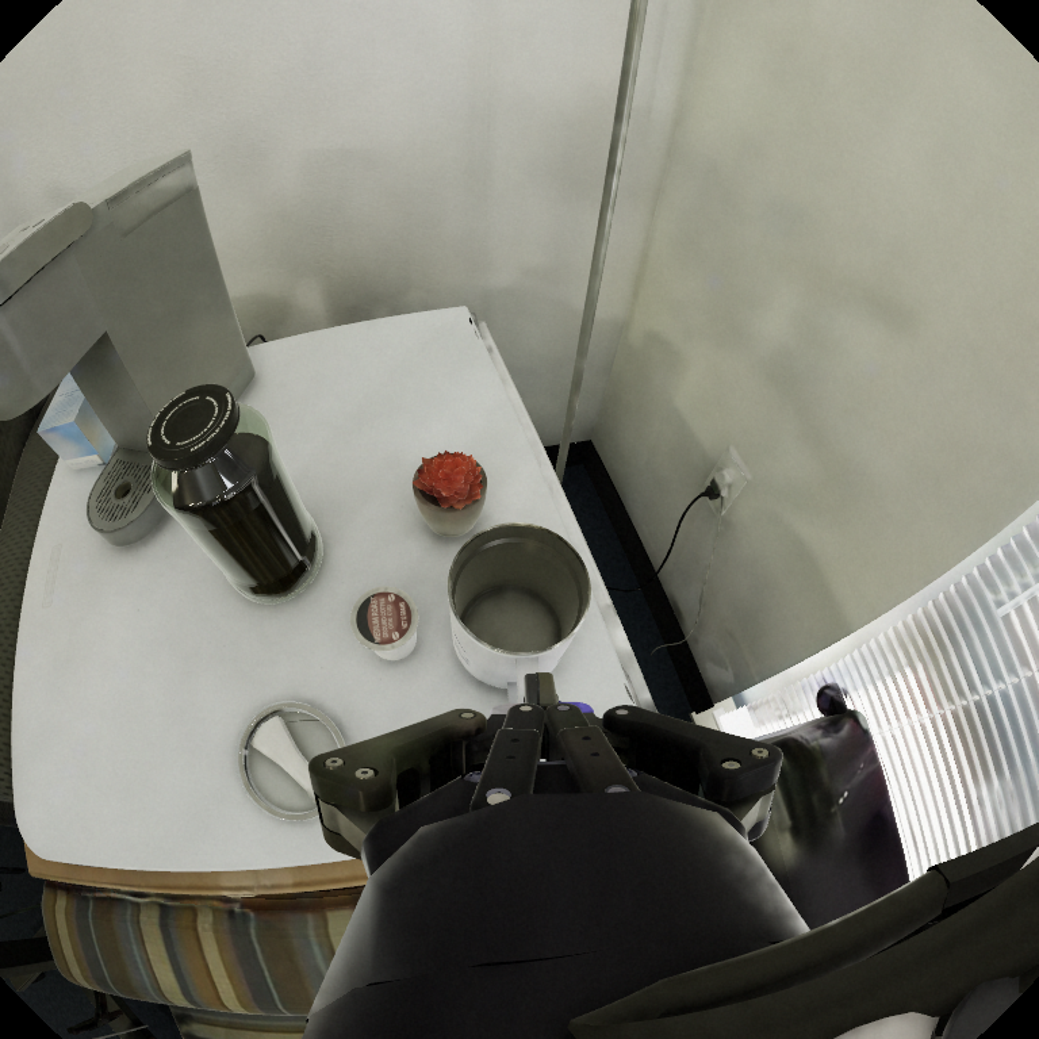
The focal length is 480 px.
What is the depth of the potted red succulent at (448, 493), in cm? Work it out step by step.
Actual span ≈ 5.8 cm
Endpoints: (413, 493), (486, 493)
Apparent span = 486 − 413 = 73 px
Distance from the camera = focal length × actual span ÷ apparent span = 480 × 5.8 ÷ 73 = 38.1 cm
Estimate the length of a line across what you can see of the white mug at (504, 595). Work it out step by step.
Actual span ≈ 8.9 cm
Endpoints: (454, 558), (569, 645)
Apparent span = √((569 − 454)² + (645 − 558)²) = 144 px
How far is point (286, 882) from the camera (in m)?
0.268
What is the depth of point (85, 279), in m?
0.219
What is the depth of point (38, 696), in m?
0.271
